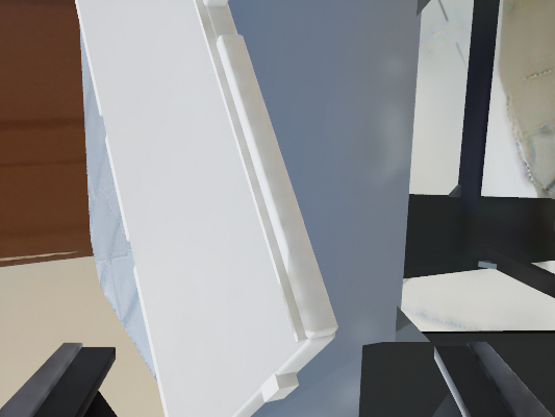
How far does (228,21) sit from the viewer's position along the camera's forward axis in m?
0.243

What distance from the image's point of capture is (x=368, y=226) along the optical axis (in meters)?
0.297

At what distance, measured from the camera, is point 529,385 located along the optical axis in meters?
0.348

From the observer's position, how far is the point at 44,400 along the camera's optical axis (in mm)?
143

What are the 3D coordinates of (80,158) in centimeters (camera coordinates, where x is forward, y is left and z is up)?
(110.5, 28.7, 7.2)

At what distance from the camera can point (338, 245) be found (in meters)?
0.295

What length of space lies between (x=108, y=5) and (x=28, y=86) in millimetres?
587

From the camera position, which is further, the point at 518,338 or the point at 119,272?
the point at 119,272

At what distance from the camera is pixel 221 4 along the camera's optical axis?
0.804 feet

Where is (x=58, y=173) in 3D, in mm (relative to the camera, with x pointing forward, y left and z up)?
(1129, 326, 52)

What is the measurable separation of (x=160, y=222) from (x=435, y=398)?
0.143 metres

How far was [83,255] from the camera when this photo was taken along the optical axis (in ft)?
4.770

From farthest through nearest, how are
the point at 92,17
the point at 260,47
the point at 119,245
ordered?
the point at 119,245 > the point at 92,17 > the point at 260,47

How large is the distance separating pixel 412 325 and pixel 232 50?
0.485 ft

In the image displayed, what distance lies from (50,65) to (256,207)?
0.739m

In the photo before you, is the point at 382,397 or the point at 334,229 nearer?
the point at 334,229

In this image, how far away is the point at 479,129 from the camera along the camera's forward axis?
0.668 m
